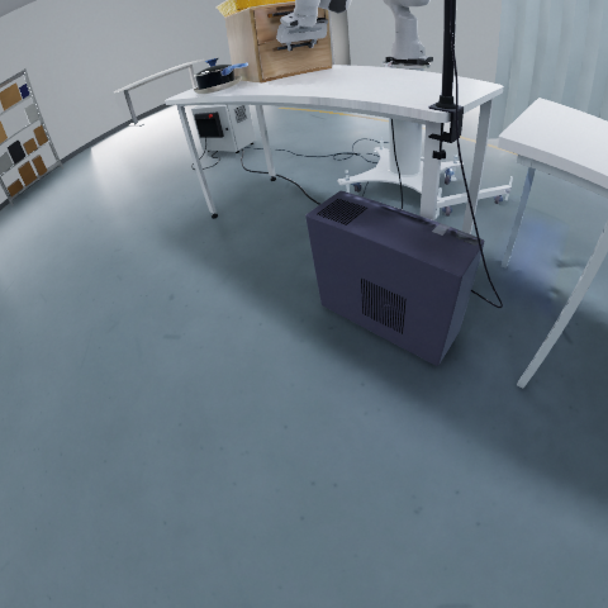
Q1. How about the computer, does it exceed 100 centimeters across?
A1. No

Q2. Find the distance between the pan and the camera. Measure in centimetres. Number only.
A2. 107.1

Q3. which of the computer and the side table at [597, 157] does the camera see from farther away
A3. computer

